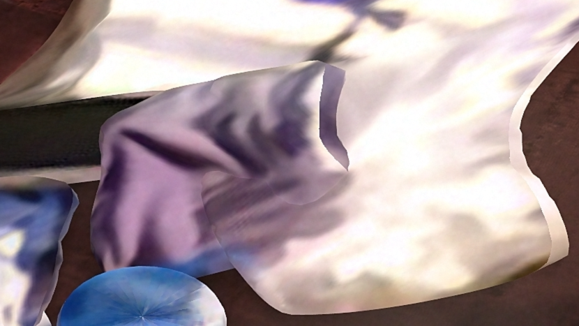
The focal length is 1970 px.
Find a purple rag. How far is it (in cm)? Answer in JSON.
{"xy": [298, 153], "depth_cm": 105.3}
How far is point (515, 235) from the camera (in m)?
1.02
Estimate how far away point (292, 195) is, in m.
1.06
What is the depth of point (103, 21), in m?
1.22
